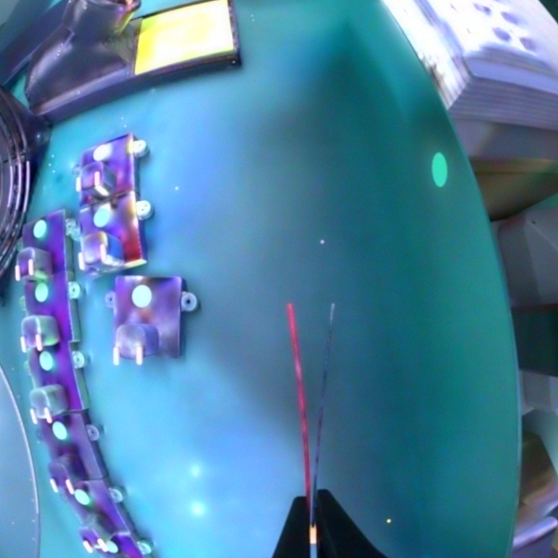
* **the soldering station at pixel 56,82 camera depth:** 0.142 m
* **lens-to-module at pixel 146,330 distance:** 0.122 m
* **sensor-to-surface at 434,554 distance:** 0.122 m
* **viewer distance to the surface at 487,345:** 0.139 m
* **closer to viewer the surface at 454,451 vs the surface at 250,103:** the surface at 454,451
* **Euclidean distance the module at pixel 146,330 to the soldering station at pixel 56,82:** 0.174 m
